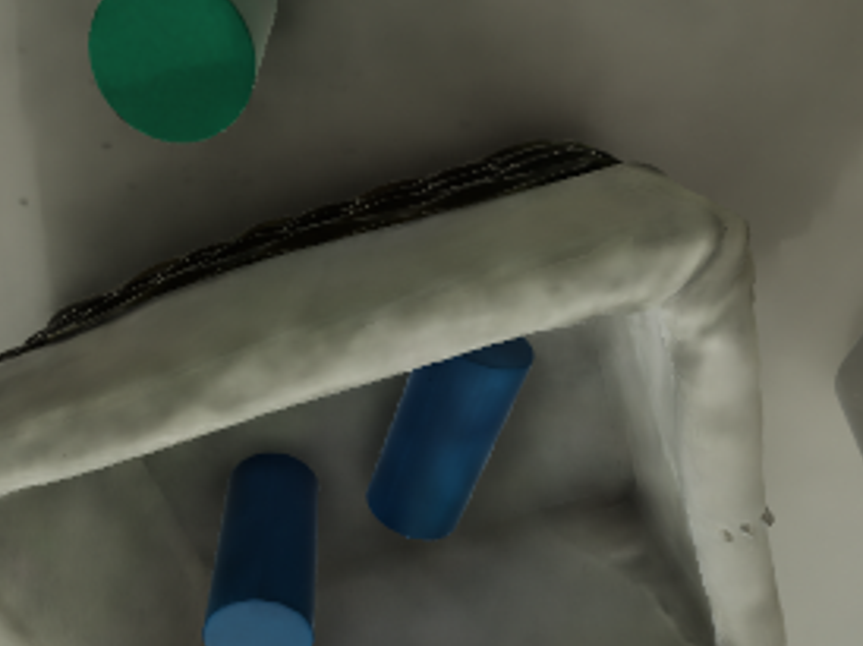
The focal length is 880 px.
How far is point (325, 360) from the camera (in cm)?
15.6
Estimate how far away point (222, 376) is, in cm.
15.9
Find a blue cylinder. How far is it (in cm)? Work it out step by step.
Position in the image: (272, 634)
Edge pixels: (214, 561), (317, 566)
Apparent size = sqrt((317 - 214)^2 + (566 - 561)^2) = 103 px
Physical size: about 2.8 cm
Depth = focal length * physical size / apparent size = 880 * 2.8 / 103 = 23.9 cm
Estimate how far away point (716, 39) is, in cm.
20.8
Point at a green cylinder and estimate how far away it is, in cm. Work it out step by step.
Position in the image: (165, 33)
Edge pixels: (98, 4), (264, 54)
Apparent size = sqrt((264 - 98)^2 + (54 - 4)^2) = 173 px
Physical size: about 2.8 cm
Depth = focal length * physical size / apparent size = 880 * 2.8 / 173 = 14.2 cm
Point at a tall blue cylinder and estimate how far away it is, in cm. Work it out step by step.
Position in the image: (433, 455)
Edge pixels: (397, 406), (493, 450)
Apparent size = sqrt((493 - 397)^2 + (450 - 406)^2) = 106 px
Physical size: about 2.8 cm
Depth = focal length * physical size / apparent size = 880 * 2.8 / 106 = 23.2 cm
